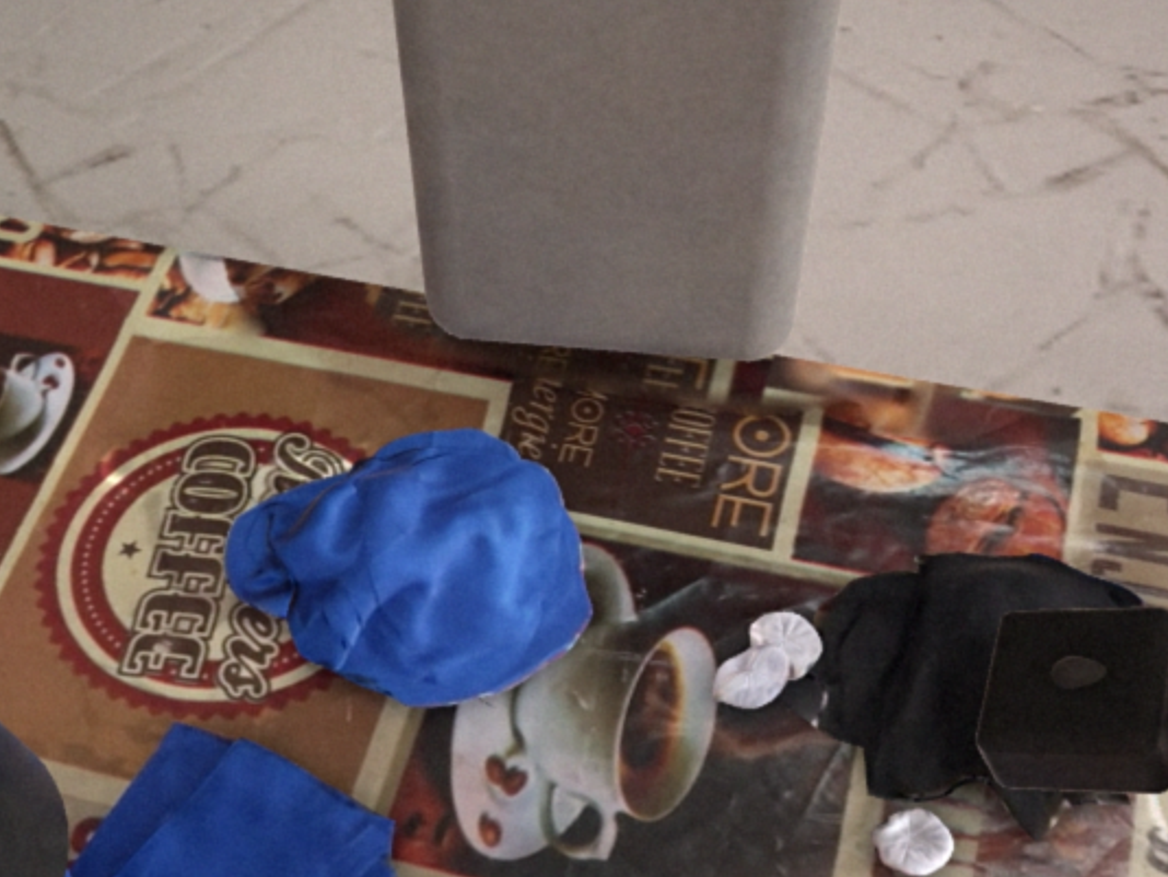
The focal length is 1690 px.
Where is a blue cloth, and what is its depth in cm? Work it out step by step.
Location: (438, 558)
Edge pixels: (289, 608), (581, 543)
Size in pixels = √((581 - 289)² + (608 - 543)²) = 299 px
Real size ≈ 13.4 cm
Distance from the camera = focal length × real size / size in pixels = 1690 × 13.4 / 299 = 75.7 cm
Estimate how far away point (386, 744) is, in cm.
71.1
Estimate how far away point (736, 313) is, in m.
0.736
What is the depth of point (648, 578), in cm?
74.7
